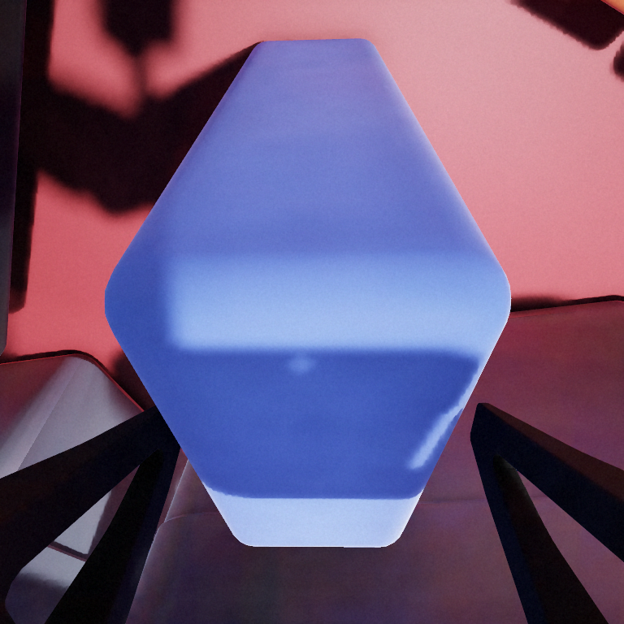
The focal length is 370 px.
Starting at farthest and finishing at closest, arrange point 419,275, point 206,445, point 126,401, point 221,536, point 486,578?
point 126,401 > point 221,536 > point 486,578 > point 206,445 > point 419,275

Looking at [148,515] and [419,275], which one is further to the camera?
[148,515]

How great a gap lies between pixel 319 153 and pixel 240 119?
1.46 inches

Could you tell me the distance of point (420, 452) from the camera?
0.091 metres

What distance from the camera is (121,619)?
3.30 inches

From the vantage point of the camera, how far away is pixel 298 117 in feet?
0.373

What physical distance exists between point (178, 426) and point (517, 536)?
0.084m

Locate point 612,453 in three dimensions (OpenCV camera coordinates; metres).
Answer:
(0.194, 0.092, 0.239)

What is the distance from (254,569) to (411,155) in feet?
0.786

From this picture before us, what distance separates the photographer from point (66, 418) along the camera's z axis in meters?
0.366

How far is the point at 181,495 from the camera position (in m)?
0.277

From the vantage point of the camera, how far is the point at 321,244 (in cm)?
6.5

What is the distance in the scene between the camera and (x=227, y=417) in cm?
8.0

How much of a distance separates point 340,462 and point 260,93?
0.413ft

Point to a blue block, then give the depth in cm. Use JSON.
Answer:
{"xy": [223, 303], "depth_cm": 6.0}

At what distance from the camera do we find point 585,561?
0.196 metres

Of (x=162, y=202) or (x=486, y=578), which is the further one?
(x=486, y=578)

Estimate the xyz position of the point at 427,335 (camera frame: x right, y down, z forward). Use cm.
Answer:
(1.9, 0.4, 6.1)
